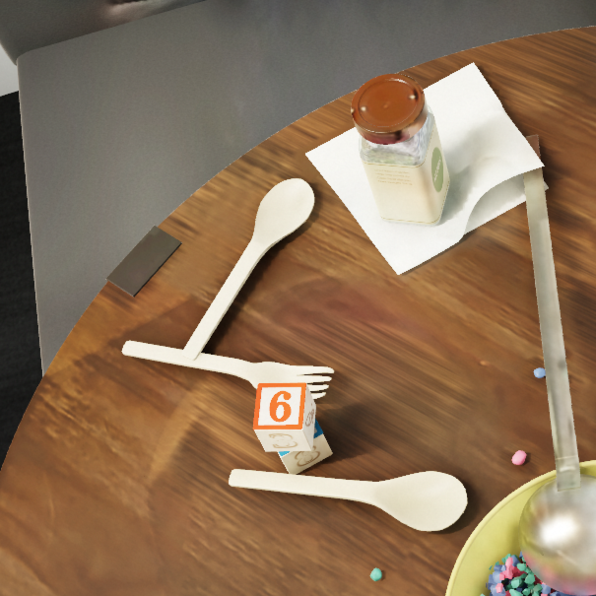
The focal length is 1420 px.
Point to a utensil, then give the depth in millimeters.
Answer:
(279, 209), 956 millimeters

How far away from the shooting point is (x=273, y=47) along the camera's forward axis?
1.951 metres

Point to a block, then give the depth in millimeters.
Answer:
[281,409], 809 millimeters

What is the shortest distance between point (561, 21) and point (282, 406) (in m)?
1.187

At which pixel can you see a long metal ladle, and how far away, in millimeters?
(553,525), 719 millimeters

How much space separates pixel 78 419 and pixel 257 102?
105.5 cm

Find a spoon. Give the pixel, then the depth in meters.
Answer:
[436,508], 0.819 meters

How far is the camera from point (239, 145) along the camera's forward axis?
73.85 inches

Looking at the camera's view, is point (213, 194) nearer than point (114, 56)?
Yes

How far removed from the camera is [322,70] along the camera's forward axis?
6.261ft

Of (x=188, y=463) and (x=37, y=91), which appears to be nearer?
(x=188, y=463)

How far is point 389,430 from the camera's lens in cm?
85.4

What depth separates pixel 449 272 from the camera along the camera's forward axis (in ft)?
2.958

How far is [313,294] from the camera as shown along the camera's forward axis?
0.917 metres

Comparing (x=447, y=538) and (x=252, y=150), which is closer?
(x=447, y=538)

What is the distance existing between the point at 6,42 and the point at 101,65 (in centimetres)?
16.0

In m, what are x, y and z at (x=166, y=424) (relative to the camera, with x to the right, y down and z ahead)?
(-0.082, 0.079, 0.893)

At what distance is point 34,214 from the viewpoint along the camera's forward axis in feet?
6.310

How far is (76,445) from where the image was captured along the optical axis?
0.901 m

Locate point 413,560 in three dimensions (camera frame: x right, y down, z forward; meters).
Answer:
(0.066, 0.149, 0.809)

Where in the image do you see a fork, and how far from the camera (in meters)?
(250,368), 0.888 meters

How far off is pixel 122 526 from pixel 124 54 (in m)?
1.262
